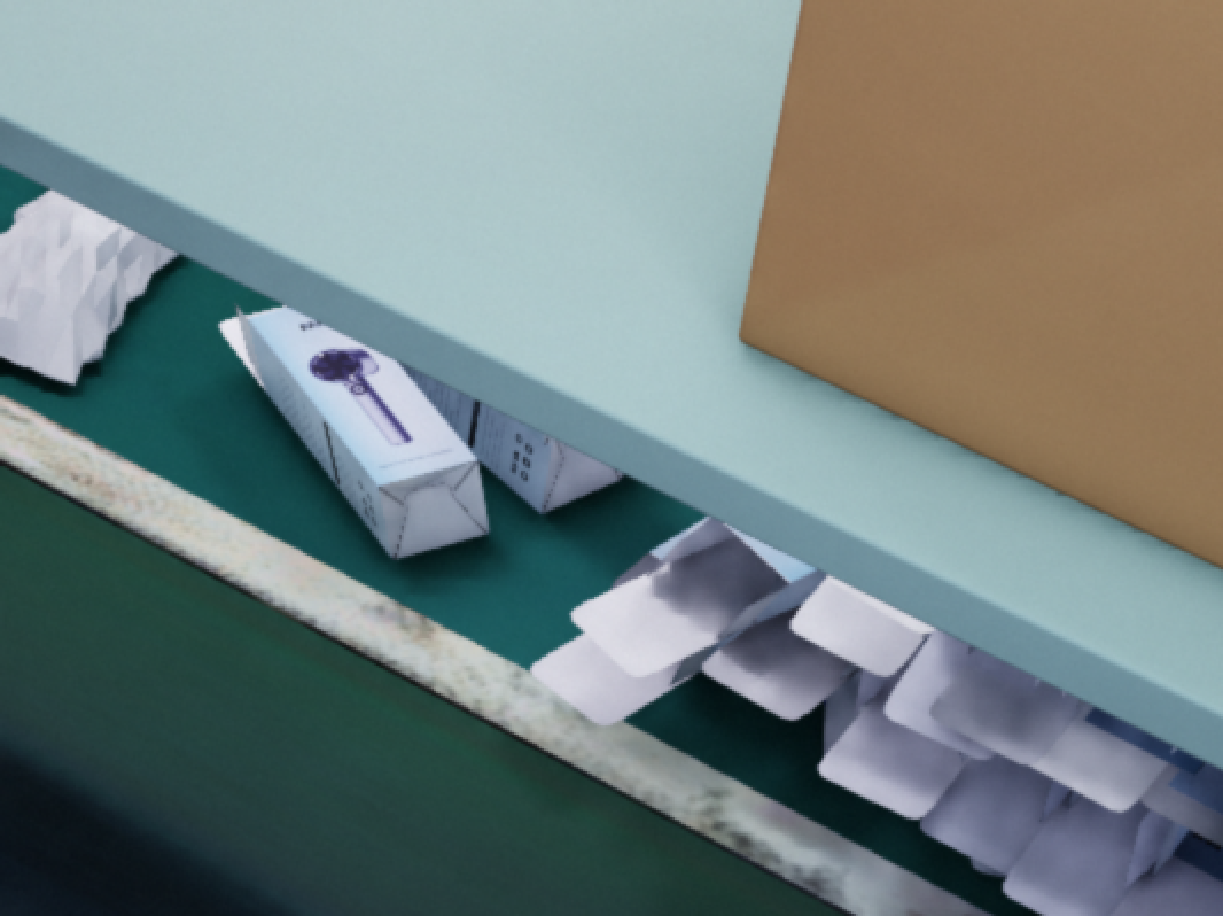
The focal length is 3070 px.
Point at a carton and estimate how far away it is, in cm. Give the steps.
Pixel: (310, 366)
Endpoints: (313, 454), (410, 380)
Apparent size = √((410 - 313)² + (454 - 380)²) = 122 px
True size ≈ 7.0 cm
Depth = focal length · true size / apparent size = 3070 · 7.0 / 122 = 176.1 cm
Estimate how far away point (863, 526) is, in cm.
88.4
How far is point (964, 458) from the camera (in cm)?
91.7
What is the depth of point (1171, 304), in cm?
85.5
